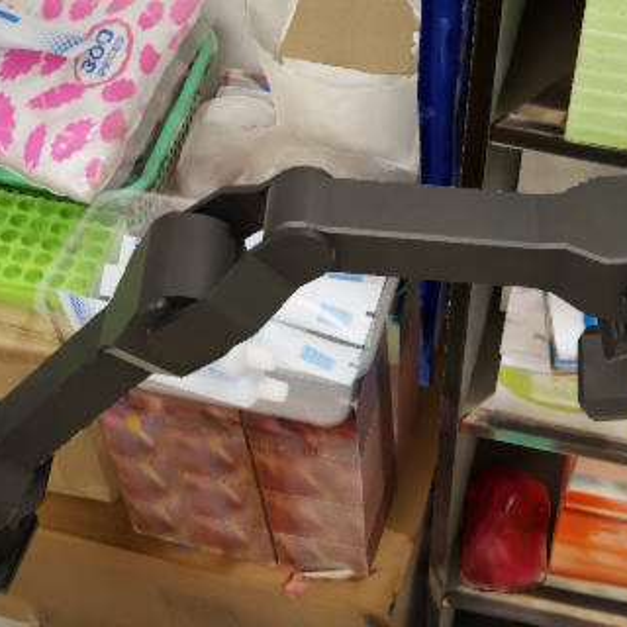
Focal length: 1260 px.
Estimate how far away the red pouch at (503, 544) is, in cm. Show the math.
Physical size ≈ 13.3 cm
Opposite edges: (500, 591), (509, 466)
Size in pixels = √((509 − 500)² + (591 − 466)²) = 125 px
Depth = focal length × physical size / size in pixels = 1260 × 13.3 / 125 = 134.1 cm
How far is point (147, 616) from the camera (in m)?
1.398
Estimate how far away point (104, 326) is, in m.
0.718
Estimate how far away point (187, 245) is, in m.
0.674
